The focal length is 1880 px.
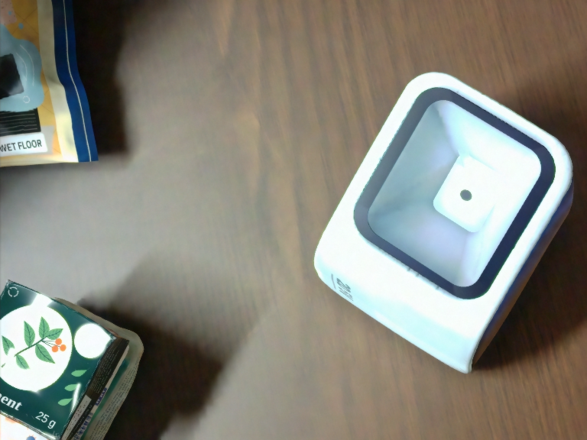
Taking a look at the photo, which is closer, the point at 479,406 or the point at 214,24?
the point at 479,406

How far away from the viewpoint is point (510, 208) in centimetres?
86.1

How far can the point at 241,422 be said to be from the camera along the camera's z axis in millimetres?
926

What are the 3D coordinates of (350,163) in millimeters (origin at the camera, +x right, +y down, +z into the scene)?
(28, -28, 942)

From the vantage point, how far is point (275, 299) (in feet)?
3.067

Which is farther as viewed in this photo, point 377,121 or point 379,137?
point 377,121

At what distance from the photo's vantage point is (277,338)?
36.64 inches

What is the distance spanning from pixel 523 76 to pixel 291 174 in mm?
125

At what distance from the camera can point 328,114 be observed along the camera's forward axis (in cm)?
94.8

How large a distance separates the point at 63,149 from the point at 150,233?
0.061 metres

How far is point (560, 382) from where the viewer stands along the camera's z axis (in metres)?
0.905

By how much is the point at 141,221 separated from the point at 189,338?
65 mm

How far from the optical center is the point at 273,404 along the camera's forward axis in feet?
3.035

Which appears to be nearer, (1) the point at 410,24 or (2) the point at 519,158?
(2) the point at 519,158

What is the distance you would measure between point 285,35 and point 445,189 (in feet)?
0.427

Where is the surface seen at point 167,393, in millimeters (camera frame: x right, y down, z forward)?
(-63, 86, 935)

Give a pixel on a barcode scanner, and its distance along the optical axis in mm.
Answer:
[444,264], 867 mm

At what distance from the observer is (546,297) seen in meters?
0.913
